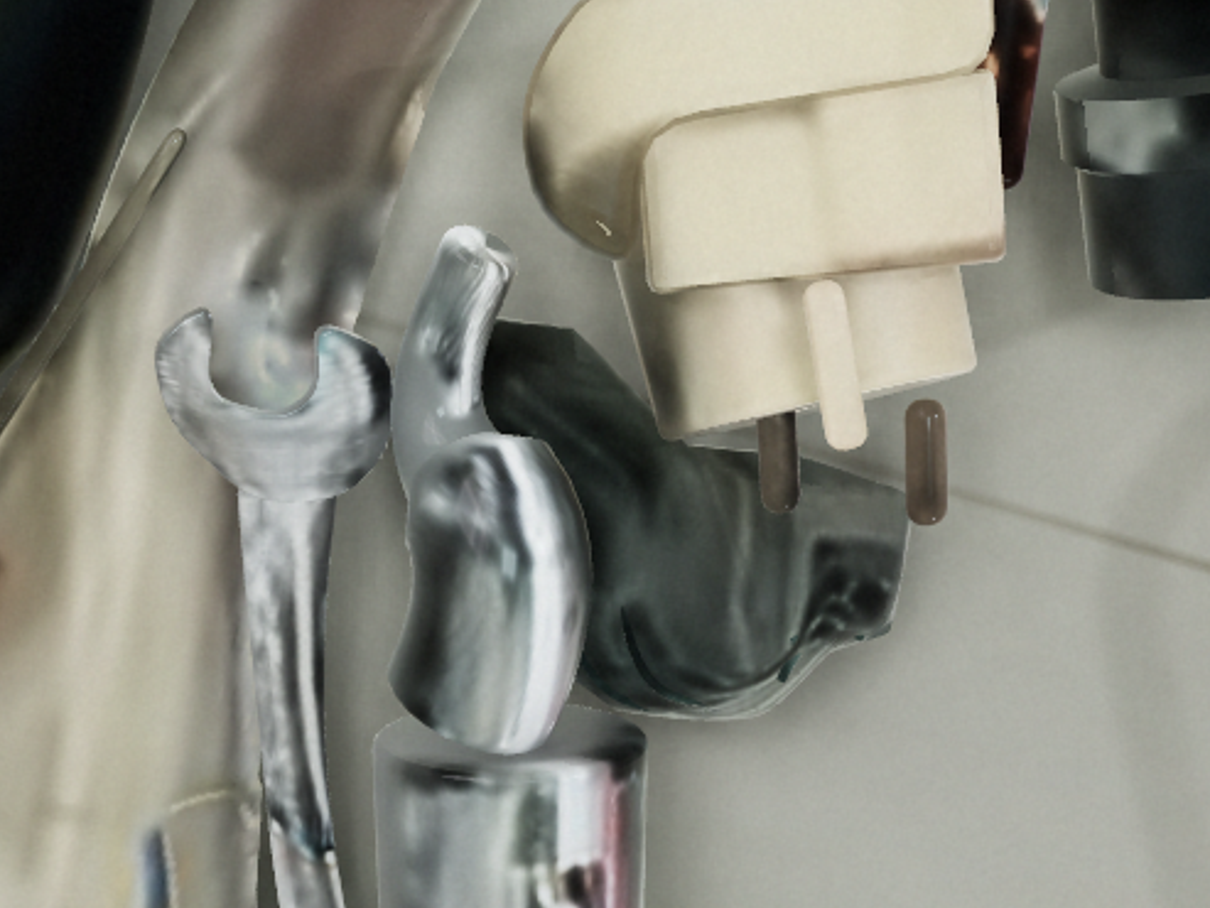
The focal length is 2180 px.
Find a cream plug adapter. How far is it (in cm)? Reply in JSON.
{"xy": [862, 67], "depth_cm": 21.6}
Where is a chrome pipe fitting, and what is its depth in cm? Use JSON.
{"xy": [553, 892], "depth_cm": 24.5}
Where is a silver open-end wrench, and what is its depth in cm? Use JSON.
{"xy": [295, 531], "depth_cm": 25.6}
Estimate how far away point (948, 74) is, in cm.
21.8
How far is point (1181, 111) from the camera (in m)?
0.225
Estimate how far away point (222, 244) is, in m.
0.251
